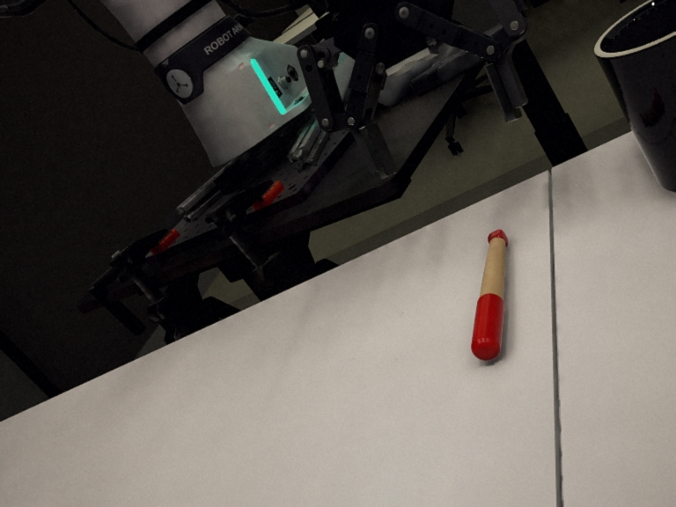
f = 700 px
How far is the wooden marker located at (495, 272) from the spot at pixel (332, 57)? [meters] distance from the wooden marker located at (495, 272) to the spot at pixel (332, 57) is roughly 0.18 m
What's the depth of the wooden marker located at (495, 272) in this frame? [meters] The wooden marker located at (495, 272) is at a depth of 0.45 m.
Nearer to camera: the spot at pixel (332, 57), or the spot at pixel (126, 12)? Weighing the spot at pixel (332, 57) against the spot at pixel (126, 12) for camera distance, the nearer is the spot at pixel (332, 57).
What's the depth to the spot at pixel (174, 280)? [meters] Relative to the camera, the spot at pixel (174, 280) sits at a depth of 0.92 m.
